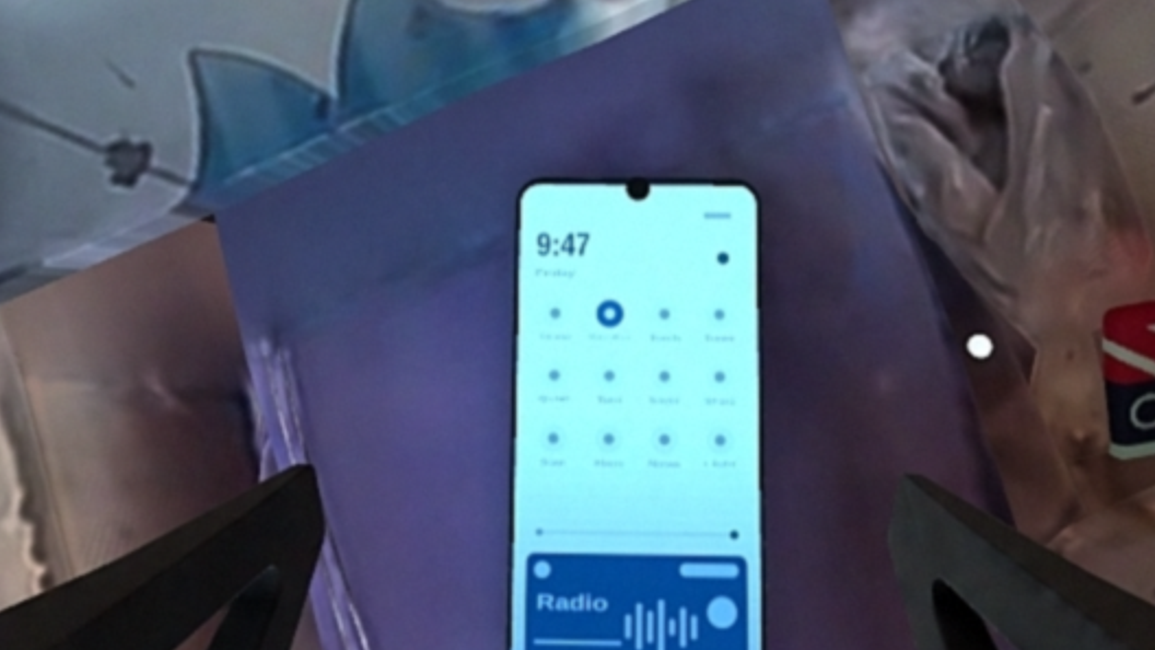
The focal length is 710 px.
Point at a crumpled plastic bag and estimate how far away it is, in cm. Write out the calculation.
Location: (1048, 252)
Edge pixels: (934, 240), (1115, 152)
Size in pixels = sqrt((1115 - 934)**2 + (240 - 152)**2) = 201 px
Physical size ~ 6.6 cm
Depth = focal length * physical size / size in pixels = 710 * 6.6 / 201 = 23.3 cm
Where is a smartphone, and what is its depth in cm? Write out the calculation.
Location: (598, 635)
Edge pixels: (510, 467), (763, 467)
Size in pixels = 763 - 510 = 253 px
Physical size ~ 7.1 cm
Depth = focal length * physical size / size in pixels = 710 * 7.1 / 253 = 19.9 cm
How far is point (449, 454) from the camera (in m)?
0.208
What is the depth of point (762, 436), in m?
0.199
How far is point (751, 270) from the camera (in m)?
0.203
